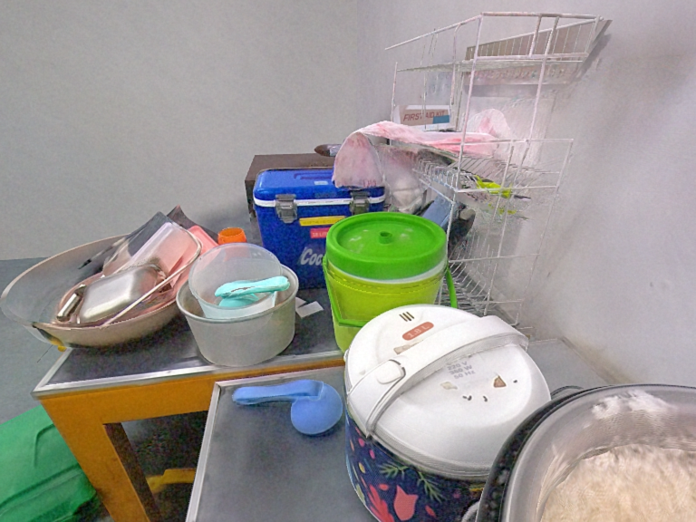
The blue plastic rice paddle seen at [325, 412] sits 56.3 cm from the camera.
The green container seen at [390, 249] lies at roughly 57.9 cm from the camera.
The 3D distance between the teal plastic scoop seen at [262, 287] and the green container seen at [390, 249] comes to 24.2 cm.
